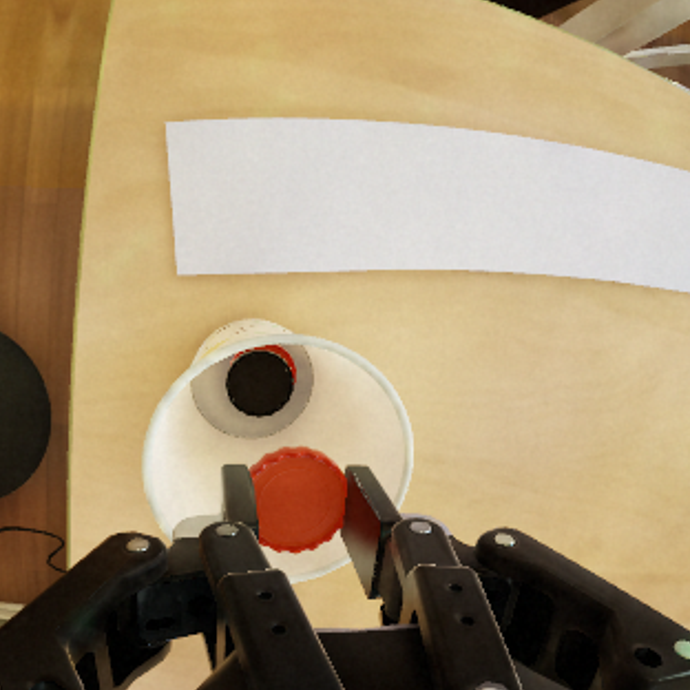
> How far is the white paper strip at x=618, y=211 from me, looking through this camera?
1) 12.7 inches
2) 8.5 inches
1
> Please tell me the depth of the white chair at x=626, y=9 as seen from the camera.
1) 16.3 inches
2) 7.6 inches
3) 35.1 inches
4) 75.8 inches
1
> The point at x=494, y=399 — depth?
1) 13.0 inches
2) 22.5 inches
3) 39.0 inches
1
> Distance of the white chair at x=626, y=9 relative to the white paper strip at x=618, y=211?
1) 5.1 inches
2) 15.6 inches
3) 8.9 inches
3
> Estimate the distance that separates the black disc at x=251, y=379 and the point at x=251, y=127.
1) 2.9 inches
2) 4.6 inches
2
